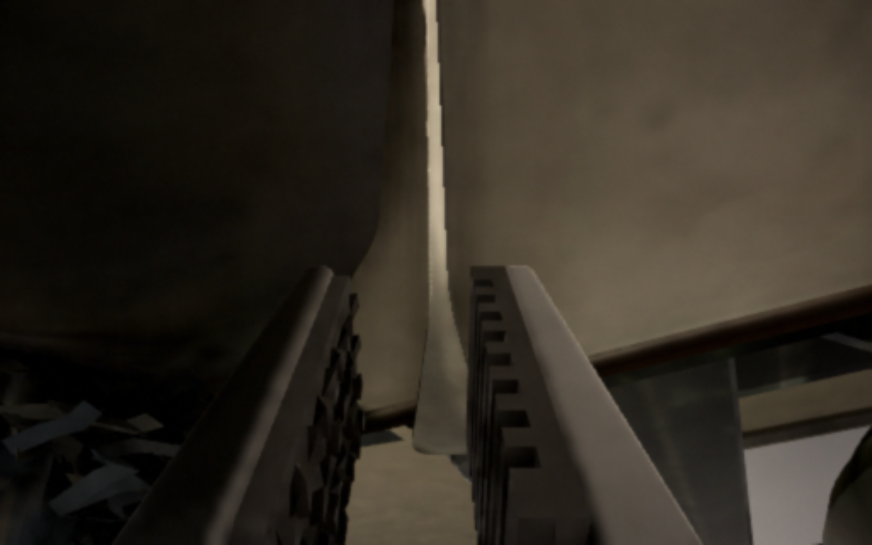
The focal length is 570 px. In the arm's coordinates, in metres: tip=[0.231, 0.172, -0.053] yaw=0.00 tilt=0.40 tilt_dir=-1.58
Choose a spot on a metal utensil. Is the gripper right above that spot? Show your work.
Metal utensil: pixel (438, 378)
Going straight down, the gripper lands at: (421, 191)
Error right in the picture ≈ 0.004 m
Error up in the picture ≈ -0.048 m
Picture right, in the arm's axes = (cos(yaw), sin(yaw)) = (cos(0.00), sin(0.00)) = (1.000, 0.000)
Picture up, in the arm's axes = (-sin(yaw), cos(yaw)) = (0.000, 1.000)
Move = error right * picture right + error up * picture up = 0.004 * (1.000, 0.000) + (-0.048) * (0.000, 1.000) = (0.004, -0.048) m
New position = tip + move = (0.231, 0.172) + (0.004, -0.048) = (0.235, 0.124) m
Distance to move = sqrt(0.004^2 + (-0.048)^2) = 0.048 m
Lined up (within 0.02 m)? 0.048 >= 0.02, so no
